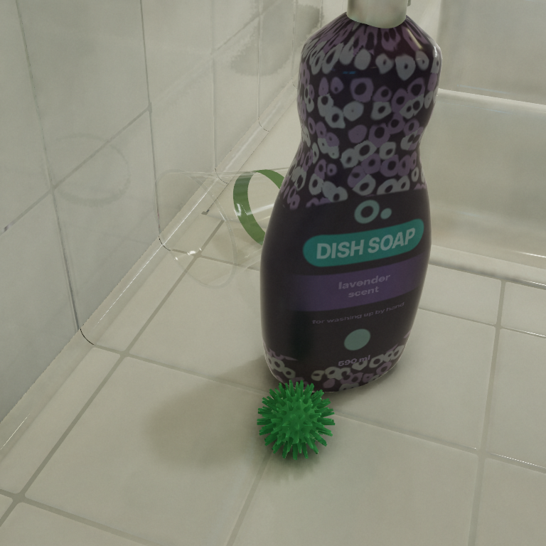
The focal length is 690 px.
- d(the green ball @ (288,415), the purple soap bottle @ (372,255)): 4 inches
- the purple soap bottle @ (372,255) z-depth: 14 inches
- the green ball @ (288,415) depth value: 14 inches
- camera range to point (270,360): 16 inches
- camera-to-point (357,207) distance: 13 inches
